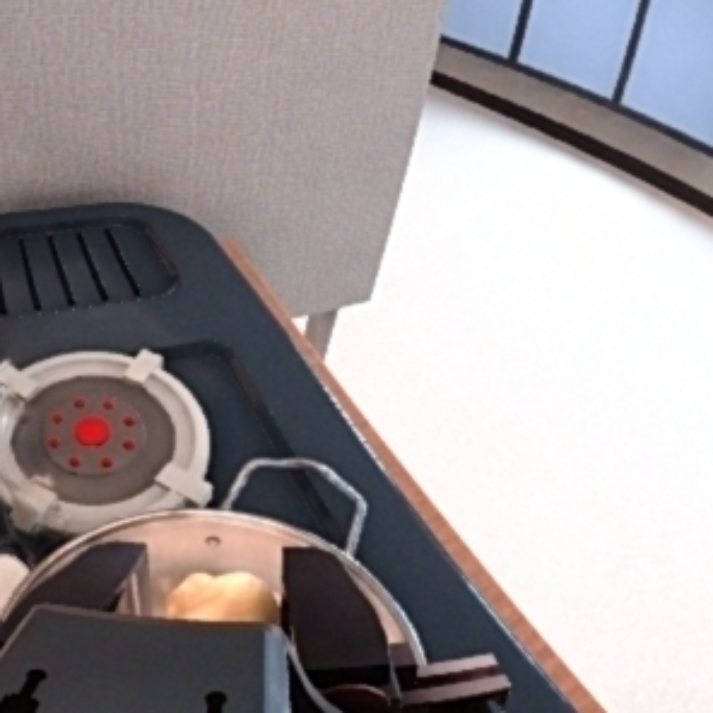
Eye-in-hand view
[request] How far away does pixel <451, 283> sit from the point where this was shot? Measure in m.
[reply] roughly 1.683m
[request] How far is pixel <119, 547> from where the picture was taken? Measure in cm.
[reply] roughly 11.4cm
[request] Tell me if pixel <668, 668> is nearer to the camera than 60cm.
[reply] no
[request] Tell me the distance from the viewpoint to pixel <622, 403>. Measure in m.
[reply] roughly 1.423m
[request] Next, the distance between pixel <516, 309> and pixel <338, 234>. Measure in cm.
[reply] roughly 129.8cm
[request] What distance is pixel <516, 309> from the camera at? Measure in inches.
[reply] roughly 65.0in
